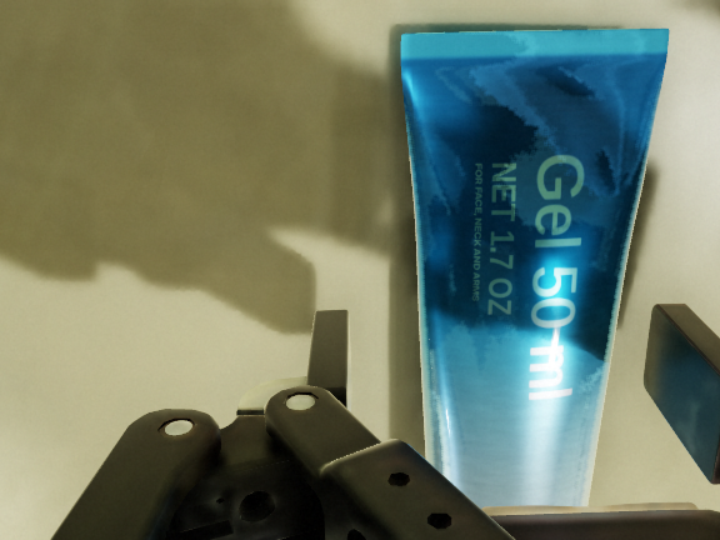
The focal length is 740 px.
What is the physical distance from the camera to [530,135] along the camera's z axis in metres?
0.146

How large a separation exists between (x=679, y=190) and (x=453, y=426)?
0.241 ft

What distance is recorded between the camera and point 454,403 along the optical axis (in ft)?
0.542

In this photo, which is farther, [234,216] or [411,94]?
[234,216]

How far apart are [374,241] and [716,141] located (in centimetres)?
7.8

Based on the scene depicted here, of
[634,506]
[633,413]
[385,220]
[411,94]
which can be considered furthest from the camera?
[633,413]

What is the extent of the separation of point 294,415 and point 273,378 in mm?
74

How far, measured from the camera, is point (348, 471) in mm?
94

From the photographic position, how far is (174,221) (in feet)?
0.548

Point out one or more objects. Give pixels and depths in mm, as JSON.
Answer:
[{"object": "blue tube", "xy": [521, 195], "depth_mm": 149}]

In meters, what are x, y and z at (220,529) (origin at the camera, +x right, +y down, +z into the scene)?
(-0.022, 0.041, 0.117)

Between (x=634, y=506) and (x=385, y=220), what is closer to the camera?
(x=634, y=506)

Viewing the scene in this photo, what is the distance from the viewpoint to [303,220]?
0.166m

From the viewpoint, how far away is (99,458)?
0.659 ft

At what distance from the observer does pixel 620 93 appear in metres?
0.146

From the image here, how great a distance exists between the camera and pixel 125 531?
91mm

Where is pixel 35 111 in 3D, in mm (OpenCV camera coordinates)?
(-67, -33, 156)

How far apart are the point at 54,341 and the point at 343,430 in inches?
4.05
